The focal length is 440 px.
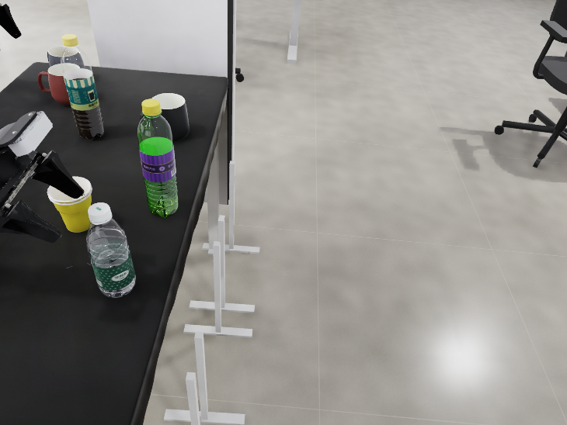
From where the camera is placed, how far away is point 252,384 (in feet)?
4.65

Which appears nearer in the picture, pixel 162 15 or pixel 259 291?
pixel 162 15

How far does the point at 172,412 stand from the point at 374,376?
662 mm

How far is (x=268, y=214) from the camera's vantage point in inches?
80.22

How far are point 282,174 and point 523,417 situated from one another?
1444mm

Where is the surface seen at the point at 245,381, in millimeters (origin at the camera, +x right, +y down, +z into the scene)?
(-123, 550, 1422)

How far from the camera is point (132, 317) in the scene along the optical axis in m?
0.70

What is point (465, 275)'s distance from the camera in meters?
1.85

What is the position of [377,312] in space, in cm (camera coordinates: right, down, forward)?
(36.1, 38.2, 167.4)

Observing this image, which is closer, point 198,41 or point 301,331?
point 198,41

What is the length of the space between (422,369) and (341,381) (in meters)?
0.29

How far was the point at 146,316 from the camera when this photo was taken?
0.71m

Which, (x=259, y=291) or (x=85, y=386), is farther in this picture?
(x=259, y=291)

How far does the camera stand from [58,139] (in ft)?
3.46

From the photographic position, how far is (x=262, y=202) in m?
2.10

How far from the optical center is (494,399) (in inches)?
57.17

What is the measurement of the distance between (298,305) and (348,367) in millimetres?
296
